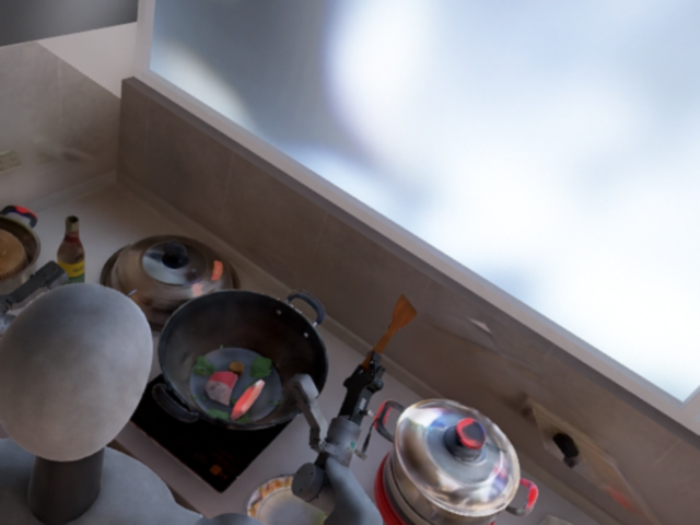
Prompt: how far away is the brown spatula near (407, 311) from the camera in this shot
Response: 1.30 m

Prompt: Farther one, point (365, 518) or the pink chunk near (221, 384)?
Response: the pink chunk near (221, 384)

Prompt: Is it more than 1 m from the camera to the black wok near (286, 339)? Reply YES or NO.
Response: YES

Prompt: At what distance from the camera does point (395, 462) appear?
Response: 1.28 m

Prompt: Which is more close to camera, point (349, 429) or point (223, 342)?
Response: point (349, 429)

